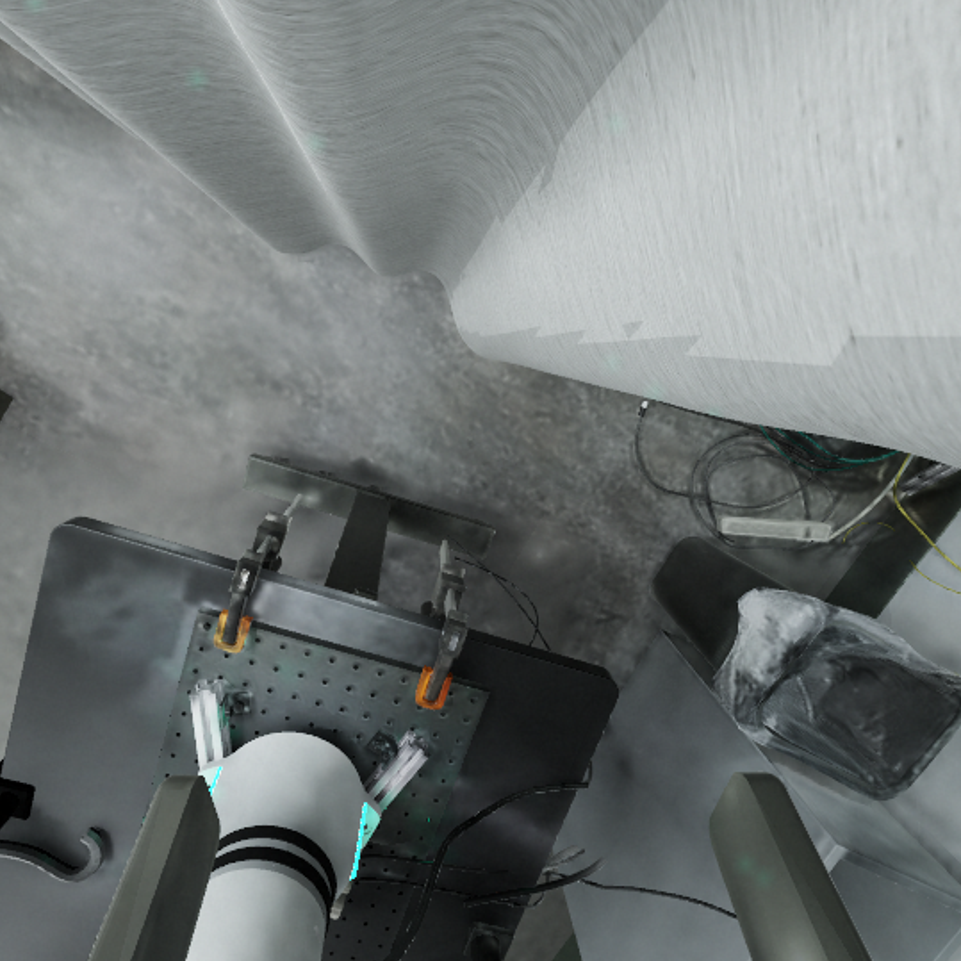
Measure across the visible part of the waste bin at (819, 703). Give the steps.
Real size ≈ 27.1 cm
Edge pixels: (763, 744), (832, 606)
Size in pixels = √((832 − 763)² + (744 − 606)²) = 154 px
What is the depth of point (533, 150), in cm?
39.0
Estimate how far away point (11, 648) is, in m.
1.494
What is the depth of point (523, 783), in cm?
65.1
